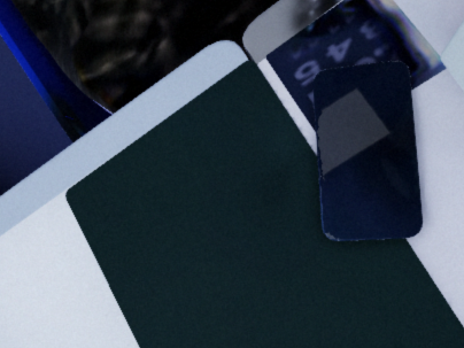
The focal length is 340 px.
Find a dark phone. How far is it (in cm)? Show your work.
Pixel: (388, 196)
Endpoints: (360, 64), (373, 240)
Size in pixels = √((373 − 360)² + (240 − 64)²) = 176 px
True size ≈ 15.5 cm
Distance from the camera = focal length × true size / size in pixels = 340 × 15.5 / 176 = 29.9 cm
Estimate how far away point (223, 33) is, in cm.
58.8
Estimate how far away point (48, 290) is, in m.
0.36
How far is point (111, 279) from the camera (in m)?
0.34
